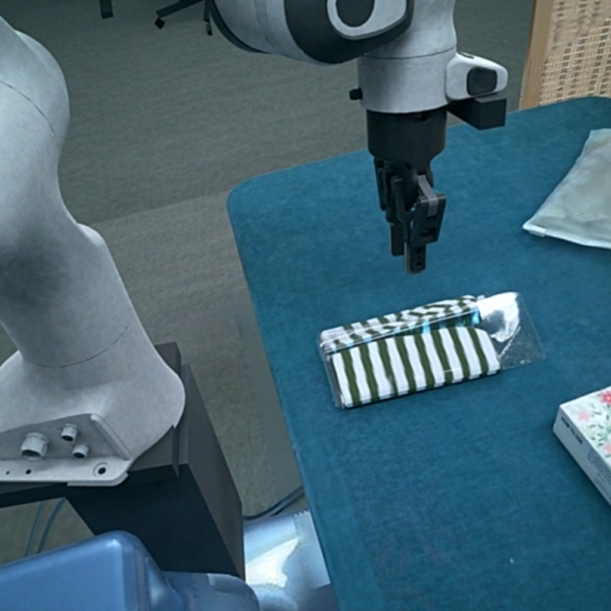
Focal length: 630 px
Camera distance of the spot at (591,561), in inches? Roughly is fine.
21

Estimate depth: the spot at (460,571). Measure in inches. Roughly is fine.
22

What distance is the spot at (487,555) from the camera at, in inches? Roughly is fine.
22

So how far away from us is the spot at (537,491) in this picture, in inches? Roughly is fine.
23

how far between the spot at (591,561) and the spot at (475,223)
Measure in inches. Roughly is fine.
19

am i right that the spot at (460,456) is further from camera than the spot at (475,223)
Nope.

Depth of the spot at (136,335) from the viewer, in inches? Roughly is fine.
24

